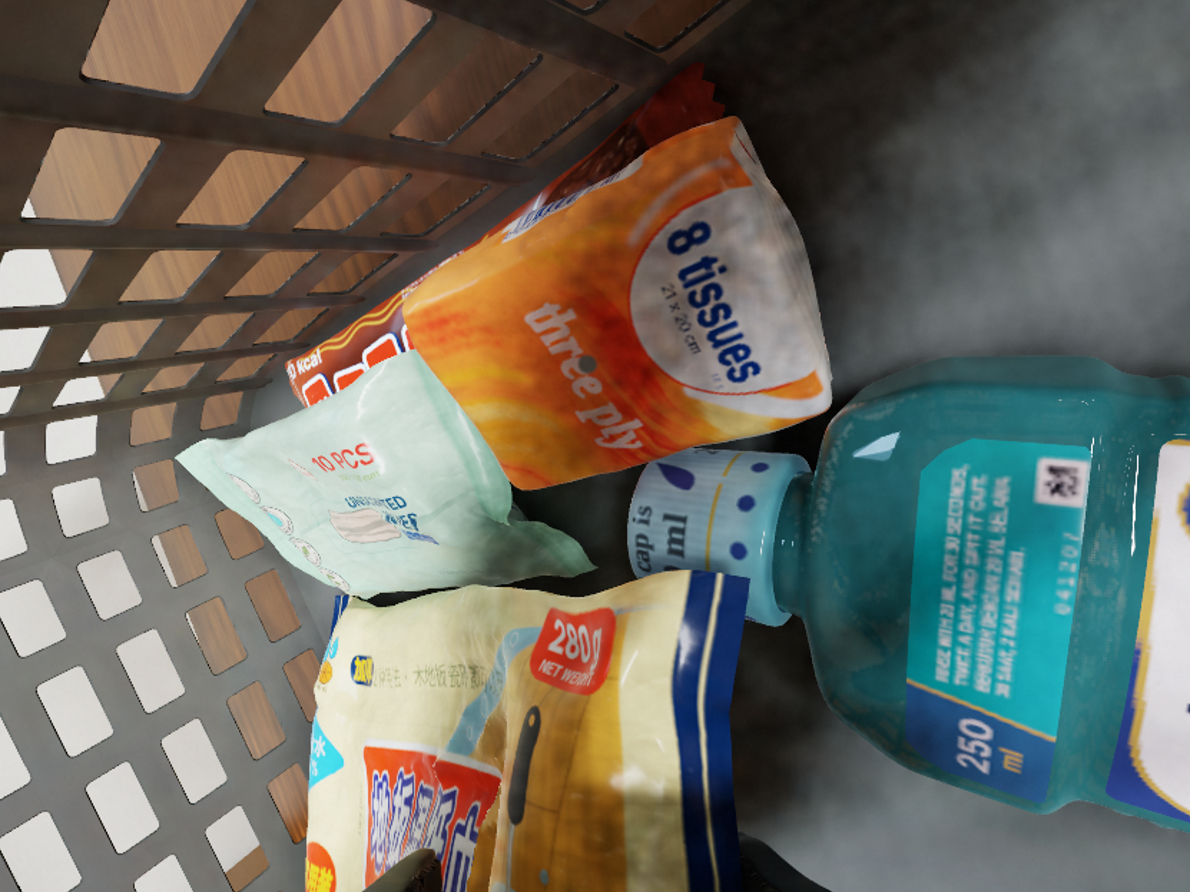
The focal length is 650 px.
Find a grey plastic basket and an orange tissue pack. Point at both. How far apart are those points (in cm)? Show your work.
Grey plastic basket: at (934, 47), depth ≈ 11.0 cm
Orange tissue pack: at (547, 354), depth ≈ 12.7 cm
Offset in the image plane ≈ 8.2 cm
Depth offset = 12.7 - 11.0 = 1.7 cm
Distance = √(offset in the image plane² + depth offset²) = √(8.2² + 1.7²) = 8.4 cm
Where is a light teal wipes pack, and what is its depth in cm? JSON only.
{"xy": [418, 500], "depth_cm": 16.7}
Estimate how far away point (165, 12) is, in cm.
27.3
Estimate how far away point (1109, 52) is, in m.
0.098
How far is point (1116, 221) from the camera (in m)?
0.104
